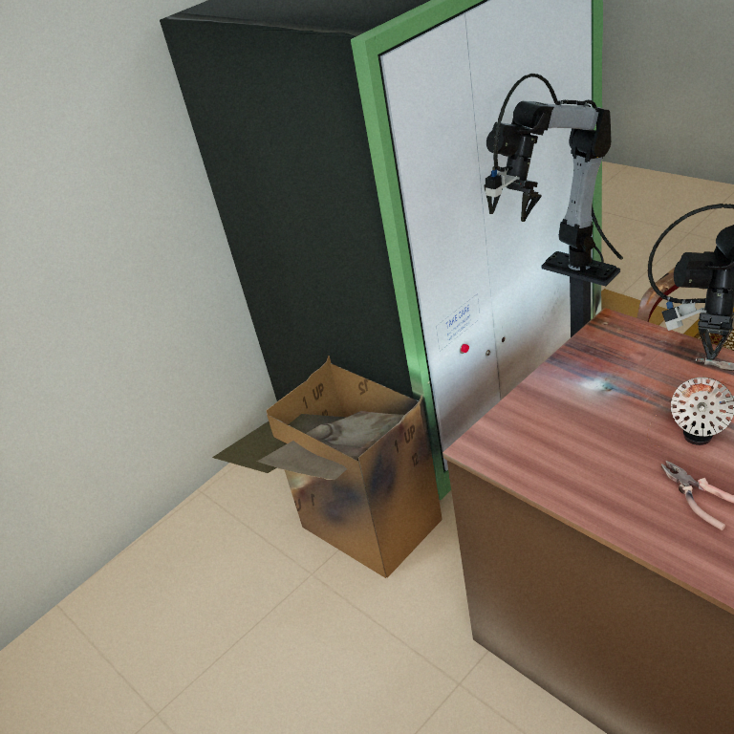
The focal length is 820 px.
1. Find the distance between the white cabinet door at [415, 85] and the brown cardboard box at [345, 498].
[a] 0.8 metres
[b] 1.2 metres
[c] 0.5 metres
[d] 0.3 metres
b
2. From this photo, how wide is the brown cardboard box?
[a] 1.3 metres
[b] 2.6 metres
[c] 0.6 metres
c
3. Which one is closer to the lens, the slotted disc or the brown cardboard box, in this image?
[a] the slotted disc
[b] the brown cardboard box
a
4. What is the depth value of the pliers?
[a] 1.7 metres
[b] 3.2 metres
[c] 5.8 metres
a
5. how far the pliers at [680, 476] from the slotted disc at [690, 392]
[a] 0.3 metres
[b] 1.0 metres
[c] 0.6 metres
[d] 0.2 metres
d
